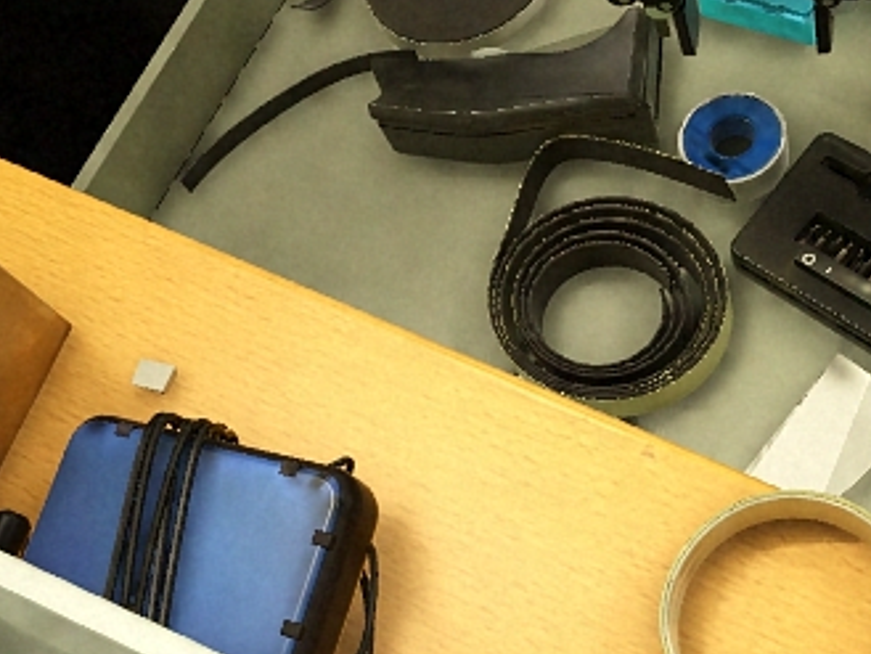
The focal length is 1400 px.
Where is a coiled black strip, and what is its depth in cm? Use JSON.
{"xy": [634, 221], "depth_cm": 69.1}
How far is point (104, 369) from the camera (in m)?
0.591
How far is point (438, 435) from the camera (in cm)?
53.6
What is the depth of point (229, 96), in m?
0.828
